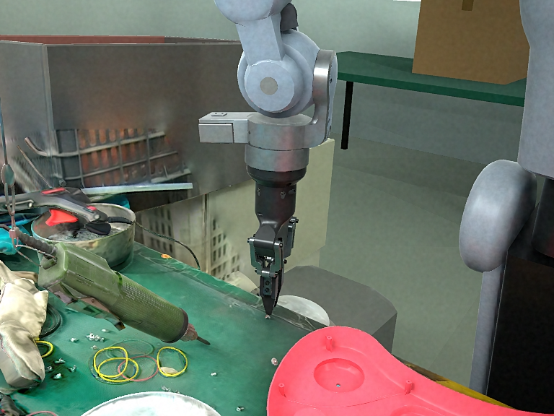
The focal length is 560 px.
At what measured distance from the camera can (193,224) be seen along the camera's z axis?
4.135 ft

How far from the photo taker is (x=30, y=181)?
937 mm

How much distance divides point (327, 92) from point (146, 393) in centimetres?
34.6

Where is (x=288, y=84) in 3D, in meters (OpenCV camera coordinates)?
(0.012, -0.126, 0.573)

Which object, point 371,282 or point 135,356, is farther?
point 371,282

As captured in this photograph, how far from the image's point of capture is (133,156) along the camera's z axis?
0.992 m

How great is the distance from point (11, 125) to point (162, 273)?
36.9cm

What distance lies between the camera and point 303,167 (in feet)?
2.090

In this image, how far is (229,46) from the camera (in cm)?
111.9

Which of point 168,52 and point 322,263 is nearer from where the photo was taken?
point 168,52

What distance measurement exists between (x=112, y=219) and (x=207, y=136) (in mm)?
257

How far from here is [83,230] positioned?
907mm

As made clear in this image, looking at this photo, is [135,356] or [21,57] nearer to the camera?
[135,356]

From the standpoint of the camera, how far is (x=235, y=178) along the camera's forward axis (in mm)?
1222

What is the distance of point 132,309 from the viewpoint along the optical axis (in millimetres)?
550

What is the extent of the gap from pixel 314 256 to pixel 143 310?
1.202m

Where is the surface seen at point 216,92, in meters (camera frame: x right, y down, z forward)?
(-0.120, -0.230, 1.120)
